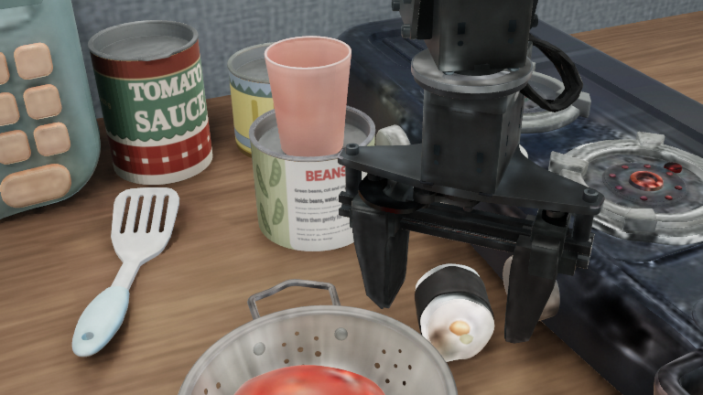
Which of the tomato sauce can at pixel (150, 95) and the spatula at pixel (87, 343) is the camera farther from? the tomato sauce can
Please compute the straight-line distance between the pink cup at pixel (313, 88) and the spatula at pixel (87, 343). 15.1 cm
So how far away from us is the pink cup at pixel (313, 88) in this picture? 36.6 cm
The spot at (506, 182) or the spot at (390, 90): which one is farther away from the camera? the spot at (390, 90)
Along the viewing direction, how far away is the spot at (13, 222)? 42.9 cm
